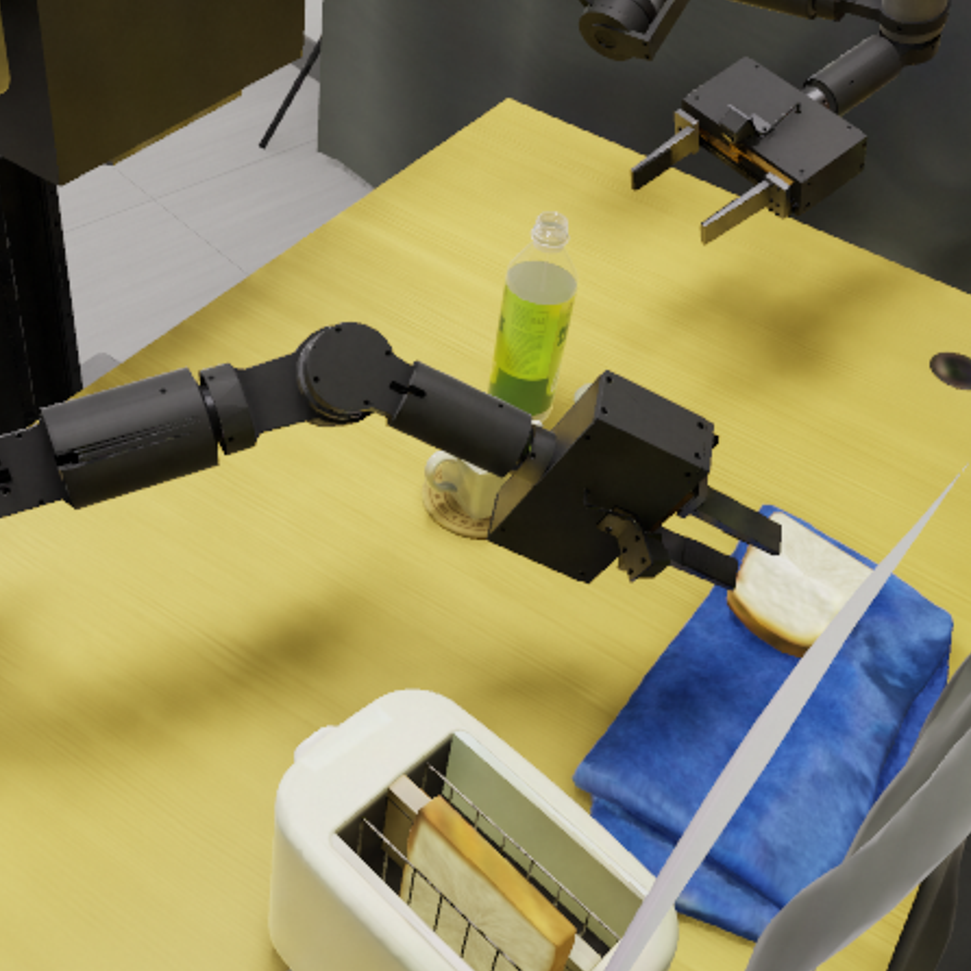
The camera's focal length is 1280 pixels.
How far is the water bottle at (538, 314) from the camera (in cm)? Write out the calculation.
Physical span ~ 6.1 cm
Edge pixels: (501, 307), (569, 321)
Span in pixels = sqrt((569 - 501)**2 + (321 - 307)**2) = 69 px
Depth = focal length * physical span / span in pixels = 1280 * 6.1 / 69 = 113.2 cm
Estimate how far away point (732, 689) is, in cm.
97.0
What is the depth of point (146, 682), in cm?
94.4
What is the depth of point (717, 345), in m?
1.329
